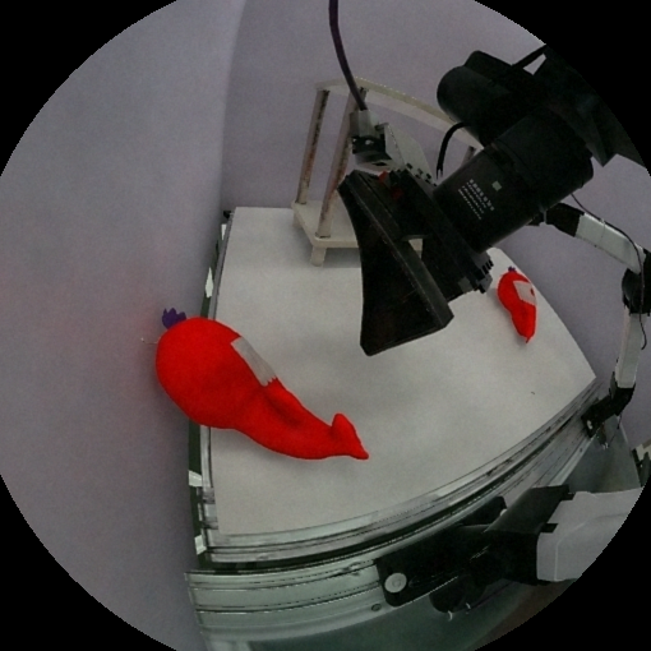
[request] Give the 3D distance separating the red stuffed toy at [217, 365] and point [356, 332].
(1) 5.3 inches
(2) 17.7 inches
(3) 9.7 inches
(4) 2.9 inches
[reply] 3
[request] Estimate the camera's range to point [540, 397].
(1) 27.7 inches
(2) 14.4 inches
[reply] 2
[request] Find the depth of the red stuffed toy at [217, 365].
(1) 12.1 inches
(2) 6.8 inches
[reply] 2
